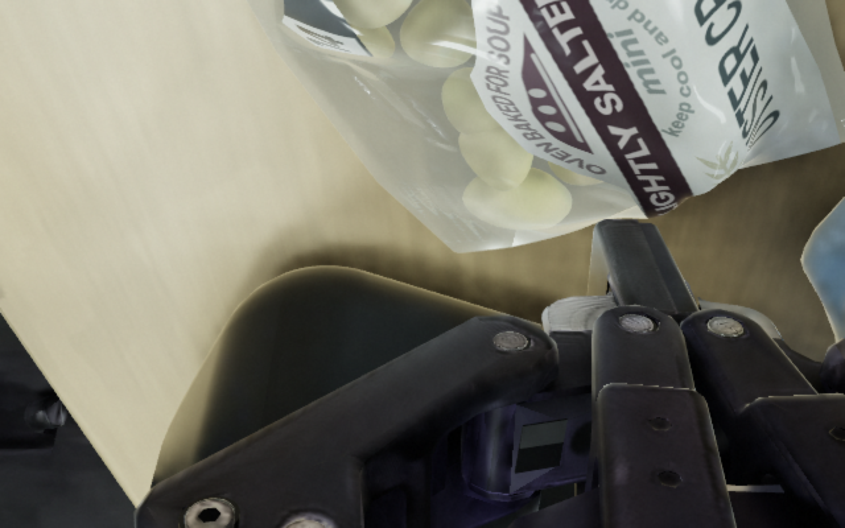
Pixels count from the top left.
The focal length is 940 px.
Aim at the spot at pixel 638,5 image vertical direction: up
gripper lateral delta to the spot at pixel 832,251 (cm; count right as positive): +5.0
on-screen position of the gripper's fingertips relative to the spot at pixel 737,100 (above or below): below
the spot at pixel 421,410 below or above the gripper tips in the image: below
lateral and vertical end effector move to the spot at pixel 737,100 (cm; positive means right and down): +2.1, -2.8
